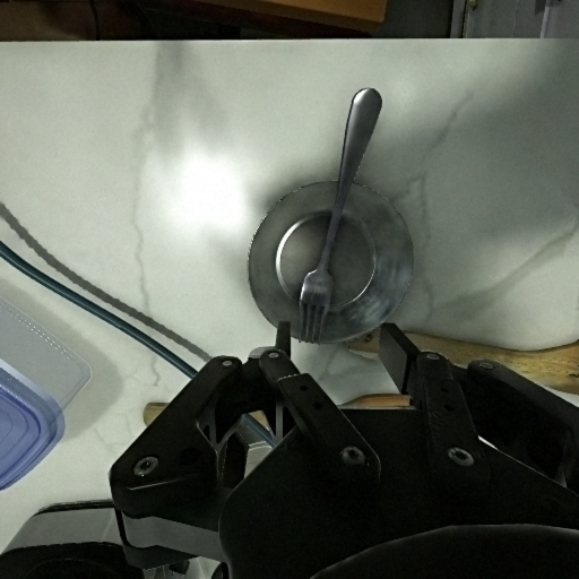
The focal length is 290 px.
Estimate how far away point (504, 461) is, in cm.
7.3
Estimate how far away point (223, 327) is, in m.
0.27
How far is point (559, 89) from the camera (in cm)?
22.7
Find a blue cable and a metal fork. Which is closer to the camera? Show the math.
Blue cable: at (89, 307), depth ≈ 22.8 cm
Metal fork: at (370, 98), depth ≈ 18.2 cm
Depths: 18.2 < 22.8
Closer: metal fork
